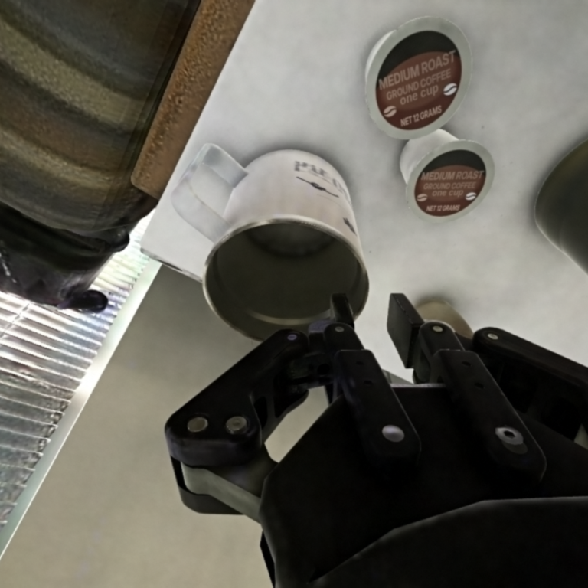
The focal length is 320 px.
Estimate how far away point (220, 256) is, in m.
0.193
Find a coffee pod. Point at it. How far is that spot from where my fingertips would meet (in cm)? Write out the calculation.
Where the fingertips would meet: pixel (365, 309), depth ≈ 17.1 cm
Coffee pod: pixel (417, 70), depth ≈ 15.0 cm
Forward = object depth - fingertip depth = 15.0 - 17.1 = -2.1 cm
Right of the fingertips ≈ 2.1 cm
Down from the fingertips ≈ -11.2 cm
Straight-line distance = √(forward² + right² + down²) = √((-2.1)² + 2.1² + (-11.2)²) = 11.6 cm
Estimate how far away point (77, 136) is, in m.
0.254
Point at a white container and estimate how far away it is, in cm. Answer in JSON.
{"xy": [257, 281], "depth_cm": 23.2}
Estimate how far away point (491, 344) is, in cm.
11.5
